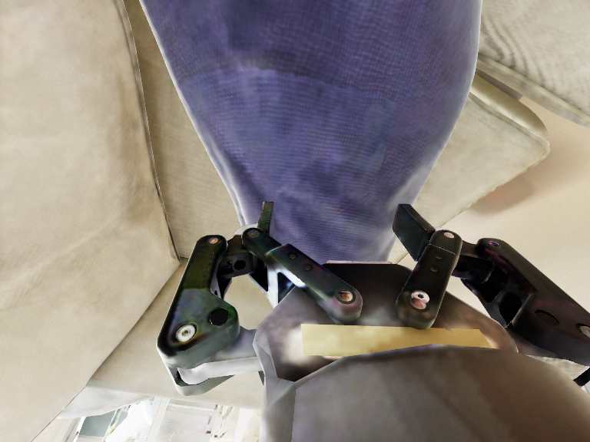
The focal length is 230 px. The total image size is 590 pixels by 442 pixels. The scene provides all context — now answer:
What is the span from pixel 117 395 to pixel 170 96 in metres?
0.688

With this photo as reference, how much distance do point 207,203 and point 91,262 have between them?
0.195 metres

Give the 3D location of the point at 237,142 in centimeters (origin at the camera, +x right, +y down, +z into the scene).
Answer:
(-3.8, -5.3, 15.2)

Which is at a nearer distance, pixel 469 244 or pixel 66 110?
pixel 469 244

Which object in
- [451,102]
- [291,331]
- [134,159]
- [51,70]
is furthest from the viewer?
[134,159]

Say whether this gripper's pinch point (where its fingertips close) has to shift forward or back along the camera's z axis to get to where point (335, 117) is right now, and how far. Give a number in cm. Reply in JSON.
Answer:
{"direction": "back", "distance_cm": 3.9}

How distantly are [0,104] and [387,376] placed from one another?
27.5cm

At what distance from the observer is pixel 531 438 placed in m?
0.028

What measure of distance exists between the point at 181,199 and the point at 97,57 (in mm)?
258

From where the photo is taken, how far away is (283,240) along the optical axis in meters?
0.219

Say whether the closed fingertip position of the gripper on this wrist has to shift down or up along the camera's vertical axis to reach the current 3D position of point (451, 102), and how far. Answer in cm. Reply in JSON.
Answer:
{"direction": "up", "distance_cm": 6.4}

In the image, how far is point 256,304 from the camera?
1.831 ft

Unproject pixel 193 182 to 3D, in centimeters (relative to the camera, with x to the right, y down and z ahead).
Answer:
(-17.8, -6.8, 39.8)

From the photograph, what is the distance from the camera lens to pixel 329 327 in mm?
72

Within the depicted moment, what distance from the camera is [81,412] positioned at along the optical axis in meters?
0.526

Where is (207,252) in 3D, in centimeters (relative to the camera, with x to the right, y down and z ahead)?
(-3.9, 1.4, 10.1)

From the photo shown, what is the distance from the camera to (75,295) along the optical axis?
0.275m

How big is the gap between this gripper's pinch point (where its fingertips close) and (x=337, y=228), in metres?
0.034

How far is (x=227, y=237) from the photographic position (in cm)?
50.3

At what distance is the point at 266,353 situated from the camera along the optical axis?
0.066 meters

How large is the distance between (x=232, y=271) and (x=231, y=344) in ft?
0.143

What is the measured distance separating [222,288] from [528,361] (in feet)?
0.347

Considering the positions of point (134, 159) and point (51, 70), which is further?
point (134, 159)

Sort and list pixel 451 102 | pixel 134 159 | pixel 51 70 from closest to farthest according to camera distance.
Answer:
pixel 451 102 < pixel 51 70 < pixel 134 159

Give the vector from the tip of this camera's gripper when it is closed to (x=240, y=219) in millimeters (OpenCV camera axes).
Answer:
(-87, 9, 79)

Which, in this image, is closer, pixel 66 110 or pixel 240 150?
pixel 240 150

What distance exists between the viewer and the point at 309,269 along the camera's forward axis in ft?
0.283
